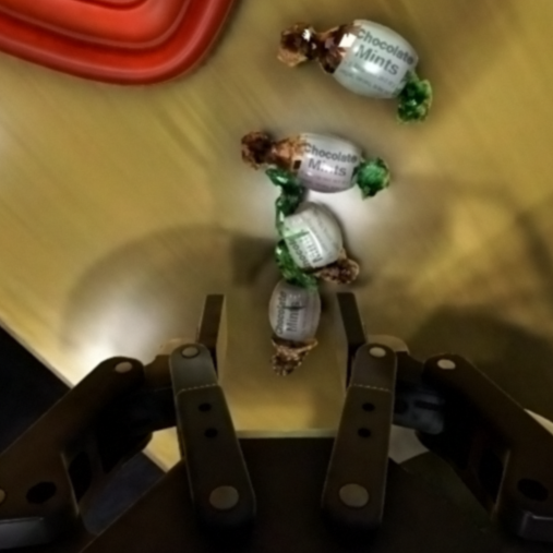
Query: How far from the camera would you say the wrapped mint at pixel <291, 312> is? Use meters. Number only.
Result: 0.201
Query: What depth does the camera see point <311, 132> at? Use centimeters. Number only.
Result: 18.0
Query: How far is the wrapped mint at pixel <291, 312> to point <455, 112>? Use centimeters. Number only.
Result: 9.3
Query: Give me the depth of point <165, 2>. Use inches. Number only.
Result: 6.5
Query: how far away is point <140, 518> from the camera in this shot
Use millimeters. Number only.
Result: 106
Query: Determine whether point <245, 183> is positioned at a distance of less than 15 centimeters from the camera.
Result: no
